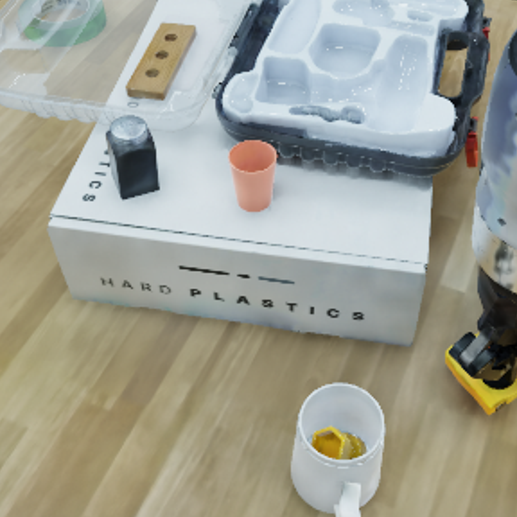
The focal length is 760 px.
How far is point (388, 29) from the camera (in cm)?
76.5
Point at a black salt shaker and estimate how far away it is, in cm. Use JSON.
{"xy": [130, 171], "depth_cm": 64.5}
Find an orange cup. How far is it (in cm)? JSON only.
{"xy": [254, 191], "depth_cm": 63.8}
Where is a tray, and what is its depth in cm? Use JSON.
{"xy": [331, 65], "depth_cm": 77.0}
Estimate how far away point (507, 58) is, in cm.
38.2
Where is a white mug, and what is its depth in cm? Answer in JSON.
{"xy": [365, 417], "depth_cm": 60.8}
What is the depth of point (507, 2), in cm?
109.5
